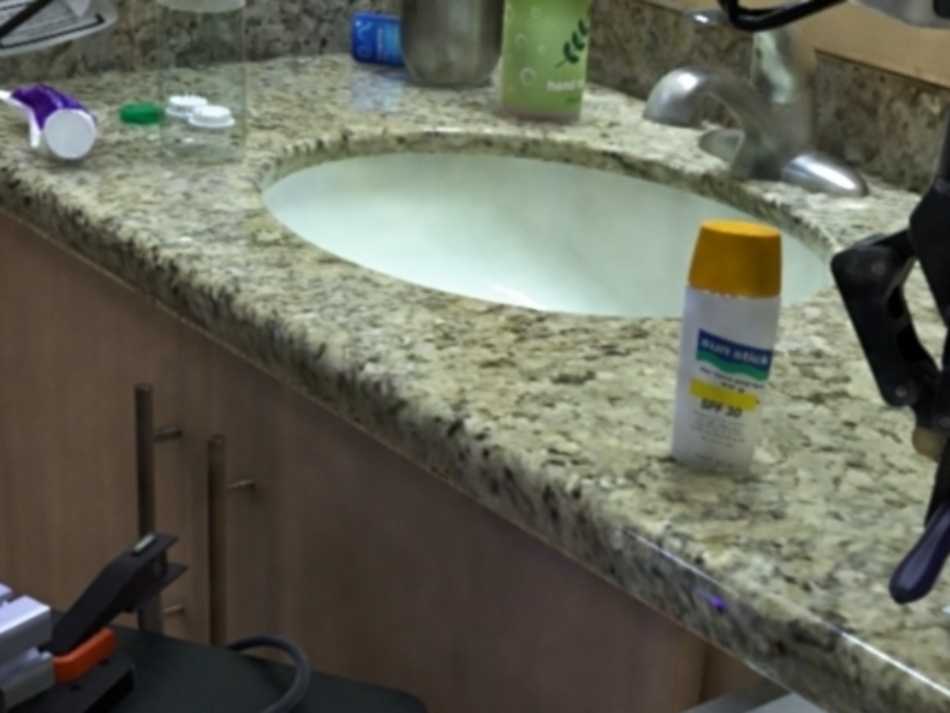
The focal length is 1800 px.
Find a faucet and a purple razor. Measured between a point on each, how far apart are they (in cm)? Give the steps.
Faucet: pixel (755, 155), depth ≈ 130.7 cm
Purple razor: pixel (928, 560), depth ≈ 61.7 cm
Offset in the image plane ≈ 29.5 cm
Depth offset = 130.7 − 61.7 = 69.0 cm
Straight-line distance = √(offset in the image plane² + depth offset²) = √(29.5² + 69.0²) = 75.0 cm
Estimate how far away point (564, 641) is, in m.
0.887
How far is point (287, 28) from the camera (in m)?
1.521
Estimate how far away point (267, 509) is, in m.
1.083
